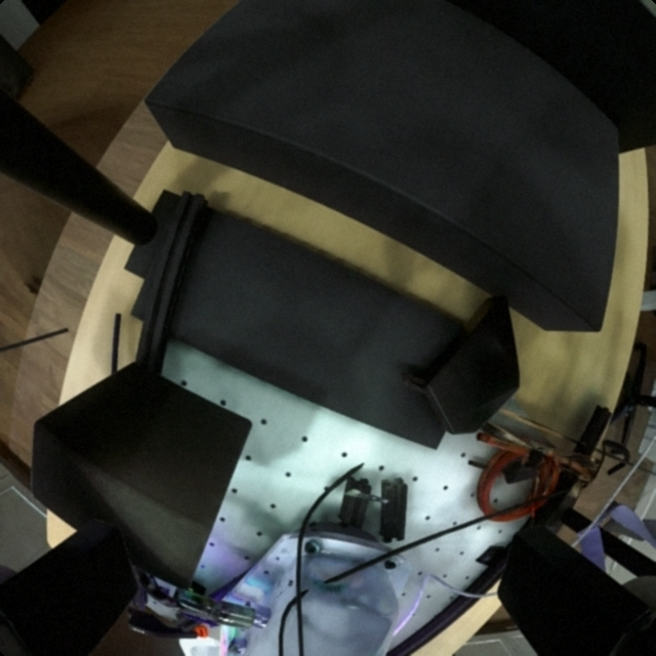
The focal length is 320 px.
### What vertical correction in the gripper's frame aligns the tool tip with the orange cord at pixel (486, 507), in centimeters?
12.9 centimeters down

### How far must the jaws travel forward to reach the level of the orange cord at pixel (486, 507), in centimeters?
22.2 centimeters

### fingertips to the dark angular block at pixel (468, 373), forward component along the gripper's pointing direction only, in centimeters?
19.3 centimeters

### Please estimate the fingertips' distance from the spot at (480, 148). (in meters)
0.277 meters

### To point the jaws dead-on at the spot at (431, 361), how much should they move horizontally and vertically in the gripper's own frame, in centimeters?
9.6 centimeters right and 3.6 centimeters up

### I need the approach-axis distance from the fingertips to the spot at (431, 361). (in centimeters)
21.4 centimeters

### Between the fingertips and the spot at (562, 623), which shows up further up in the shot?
The fingertips

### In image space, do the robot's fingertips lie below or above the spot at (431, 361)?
Below

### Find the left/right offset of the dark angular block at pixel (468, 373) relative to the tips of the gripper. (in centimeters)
12.5 centimeters right

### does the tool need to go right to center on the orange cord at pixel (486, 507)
Yes

